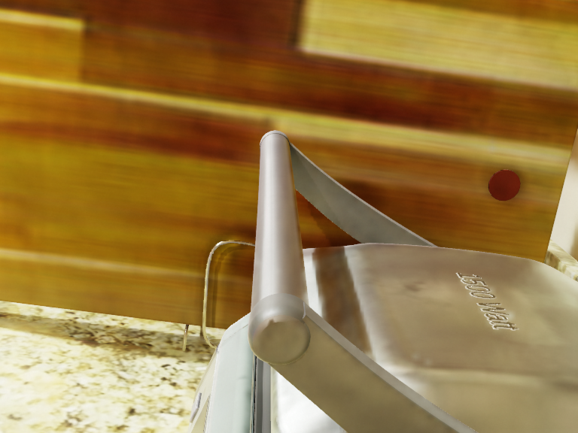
How far off is the bent metal bar at 210,344 from whoever took this picture? Reply in plain English. -> Depth: 65.3 centimeters.
Which is the far one, the spot at 363,197 or the spot at 381,268? Reply in plain English. -> The spot at 363,197, by depth.
which of the spot at 549,382 and the spot at 535,51 does the camera see from farther away
Reply in plain English. -> The spot at 535,51 is farther.
The spot at 20,37: less than 78 centimeters from camera? -> Yes.
Please tell me the depth of the spot at 519,110 as seen from the camera. Reply in plain English. -> I'd say 61.8 centimeters.
I'd like the distance from the camera to the spot at 345,59. Reply in plain English. -> Around 60.4 centimeters.
Length of the straight line joining the bent metal bar at 210,344 and the spot at 549,382? Reply in plain English. -> About 36.6 centimeters, straight-line.
The spot at 519,110 and the spot at 363,197: distance? Reply in plain English. -> The distance is about 13.9 centimeters.
